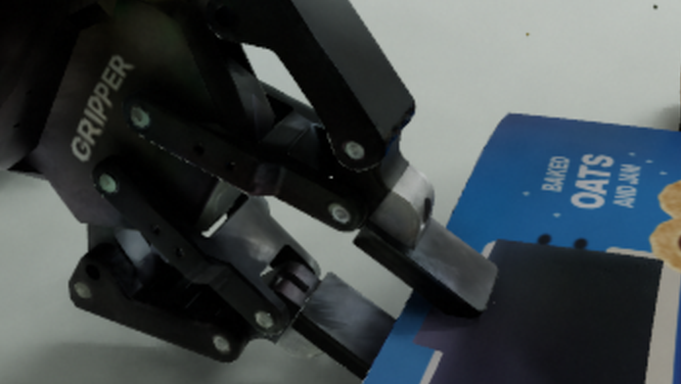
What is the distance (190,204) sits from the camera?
0.753ft

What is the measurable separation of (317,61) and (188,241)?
0.067 m

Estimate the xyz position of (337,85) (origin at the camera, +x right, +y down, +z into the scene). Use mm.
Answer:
(-1, -25, 191)

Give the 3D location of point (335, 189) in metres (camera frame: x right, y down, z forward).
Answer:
(-0.001, -0.001, 0.206)

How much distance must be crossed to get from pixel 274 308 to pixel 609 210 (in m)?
0.107

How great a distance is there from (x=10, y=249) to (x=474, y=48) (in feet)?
0.971

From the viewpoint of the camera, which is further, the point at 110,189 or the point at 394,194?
the point at 110,189

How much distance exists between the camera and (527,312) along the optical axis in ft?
0.696

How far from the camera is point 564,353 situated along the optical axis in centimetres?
19.7

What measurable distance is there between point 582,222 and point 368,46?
0.299 feet

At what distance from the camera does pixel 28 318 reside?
29.3 cm

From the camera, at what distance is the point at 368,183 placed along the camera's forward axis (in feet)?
0.681

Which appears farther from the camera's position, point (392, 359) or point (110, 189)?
point (110, 189)

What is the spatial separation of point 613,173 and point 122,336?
0.172m

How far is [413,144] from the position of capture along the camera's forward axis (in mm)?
393

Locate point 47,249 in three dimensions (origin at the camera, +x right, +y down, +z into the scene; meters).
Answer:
(-0.113, 0.021, 0.330)

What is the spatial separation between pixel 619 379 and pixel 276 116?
11.2 centimetres

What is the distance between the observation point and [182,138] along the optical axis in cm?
21.1

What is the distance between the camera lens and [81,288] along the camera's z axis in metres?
0.259

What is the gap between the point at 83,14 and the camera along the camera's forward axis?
0.688 ft
